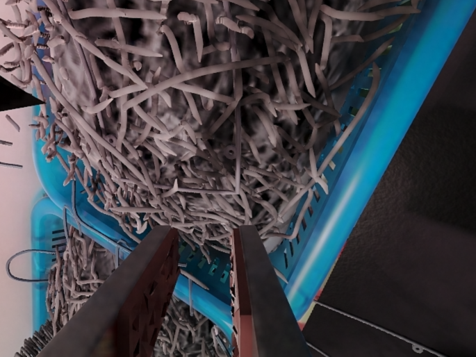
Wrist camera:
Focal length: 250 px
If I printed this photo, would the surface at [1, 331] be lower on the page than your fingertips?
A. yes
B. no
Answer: A. yes
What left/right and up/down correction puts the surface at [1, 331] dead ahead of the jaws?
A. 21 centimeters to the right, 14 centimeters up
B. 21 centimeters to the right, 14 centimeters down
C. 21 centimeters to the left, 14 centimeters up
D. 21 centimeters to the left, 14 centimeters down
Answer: D. 21 centimeters to the left, 14 centimeters down
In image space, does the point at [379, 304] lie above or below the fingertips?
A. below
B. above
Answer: A. below
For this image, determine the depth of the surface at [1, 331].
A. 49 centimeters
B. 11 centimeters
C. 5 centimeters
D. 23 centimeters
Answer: D. 23 centimeters
